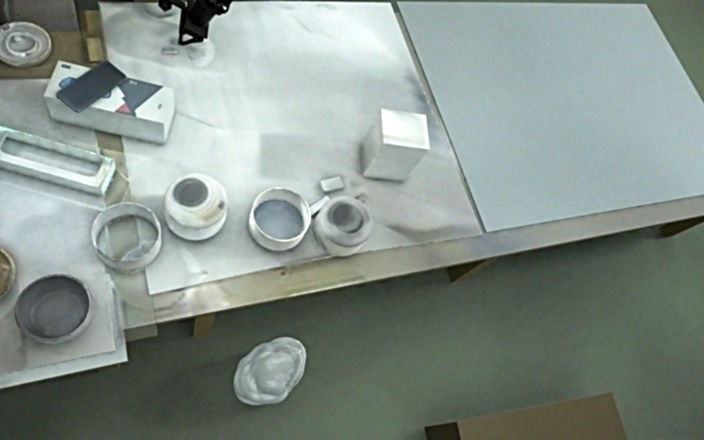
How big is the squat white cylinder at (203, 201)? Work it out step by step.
True span ≈ 14.1 cm
Opposite edges: (163, 201), (227, 201)
Span in pixels = 227 − 163 = 64 px
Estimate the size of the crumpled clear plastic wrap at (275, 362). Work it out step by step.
True span ≈ 21.9 cm
Opposite edges: (243, 402), (295, 339)
Span in pixels = √((295 − 243)² + (402 − 339)²) = 82 px
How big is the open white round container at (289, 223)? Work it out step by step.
True span ≈ 15.7 cm
Opposite edges: (264, 247), (292, 190)
Span in pixels = √((292 − 264)² + (247 − 190)²) = 64 px
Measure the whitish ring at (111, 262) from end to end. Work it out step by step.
True span ≈ 14.9 cm
Opposite edges: (91, 236), (161, 236)
Span in pixels = 161 − 91 = 70 px
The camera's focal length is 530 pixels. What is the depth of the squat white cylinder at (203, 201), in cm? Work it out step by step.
Depth = focal length × true span / span in pixels = 530 × 14.1 / 64 = 116.8 cm
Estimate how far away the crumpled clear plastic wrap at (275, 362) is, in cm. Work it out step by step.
Depth = focal length × true span / span in pixels = 530 × 21.9 / 82 = 141.5 cm
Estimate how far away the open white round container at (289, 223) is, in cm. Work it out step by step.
Depth = focal length × true span / span in pixels = 530 × 15.7 / 64 = 130.0 cm
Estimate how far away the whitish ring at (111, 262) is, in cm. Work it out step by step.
Depth = focal length × true span / span in pixels = 530 × 14.9 / 70 = 112.8 cm
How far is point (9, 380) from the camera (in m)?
1.072
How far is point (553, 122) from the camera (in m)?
1.824
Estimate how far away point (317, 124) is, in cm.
153.7
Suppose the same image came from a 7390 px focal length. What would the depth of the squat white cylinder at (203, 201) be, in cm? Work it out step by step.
Depth = focal length × true span / span in pixels = 7390 × 14.1 / 64 = 1628.1 cm
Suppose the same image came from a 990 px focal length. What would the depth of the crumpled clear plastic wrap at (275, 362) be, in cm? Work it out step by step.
Depth = focal length × true span / span in pixels = 990 × 21.9 / 82 = 264.4 cm
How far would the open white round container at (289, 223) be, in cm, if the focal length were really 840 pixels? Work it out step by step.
Depth = focal length × true span / span in pixels = 840 × 15.7 / 64 = 206.1 cm
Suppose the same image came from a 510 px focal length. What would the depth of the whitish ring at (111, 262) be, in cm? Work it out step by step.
Depth = focal length × true span / span in pixels = 510 × 14.9 / 70 = 108.6 cm
